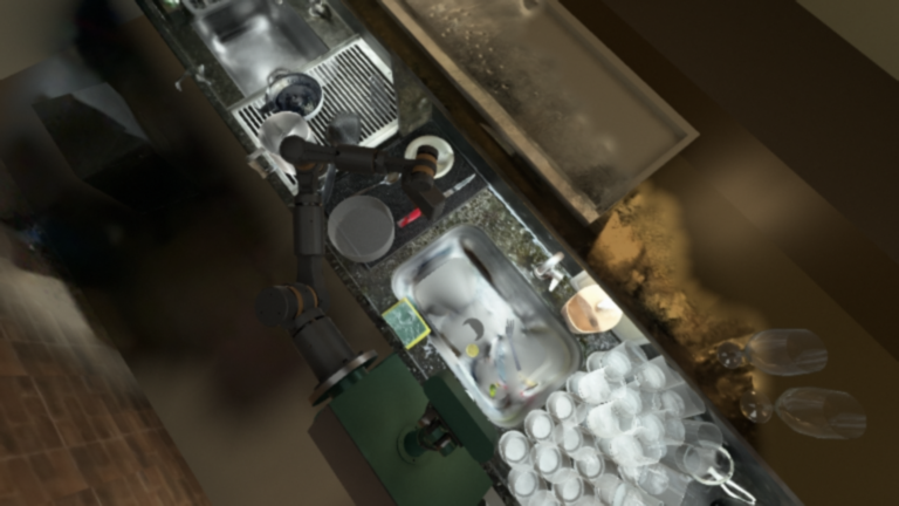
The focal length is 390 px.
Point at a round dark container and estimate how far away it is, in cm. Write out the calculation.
Location: (292, 87)
Opposite edges: (265, 91), (323, 98)
Apparent size = sqrt((323 - 265)**2 + (98 - 91)**2) = 58 px
True size ~ 18.3 cm
Distance from the camera = focal length * true size / apparent size = 390 * 18.3 / 58 = 123.1 cm
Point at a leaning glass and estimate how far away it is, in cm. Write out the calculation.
Location: (658, 426)
Opposite edges: (660, 409), (660, 444)
Apparent size = 444 - 409 = 35 px
True size ~ 8.0 cm
Distance from the camera = focal length * true size / apparent size = 390 * 8.0 / 35 = 89.1 cm
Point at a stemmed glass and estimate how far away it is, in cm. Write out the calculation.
Location: (803, 410)
Opposite edges: (800, 433), (807, 386)
Apparent size = sqrt((807 - 800)**2 + (433 - 386)**2) = 48 px
True size ~ 6.9 cm
Distance from the camera = focal length * true size / apparent size = 390 * 6.9 / 48 = 56.1 cm
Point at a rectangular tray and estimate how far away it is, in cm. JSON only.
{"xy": [558, 122], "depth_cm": 79.4}
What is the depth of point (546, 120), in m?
0.794
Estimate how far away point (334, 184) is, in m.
1.215
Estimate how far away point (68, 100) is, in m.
1.801
